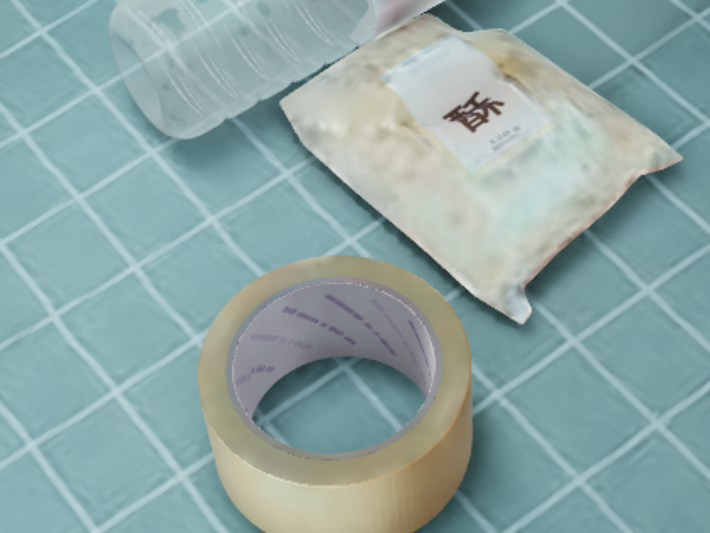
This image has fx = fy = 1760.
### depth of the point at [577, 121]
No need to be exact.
roughly 28 in

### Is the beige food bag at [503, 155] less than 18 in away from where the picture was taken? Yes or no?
no

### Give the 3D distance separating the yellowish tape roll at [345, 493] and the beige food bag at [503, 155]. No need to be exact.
roughly 7 in

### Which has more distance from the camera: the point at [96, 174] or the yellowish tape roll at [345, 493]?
the point at [96, 174]

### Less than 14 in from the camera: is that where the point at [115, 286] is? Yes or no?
no

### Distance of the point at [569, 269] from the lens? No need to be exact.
roughly 28 in

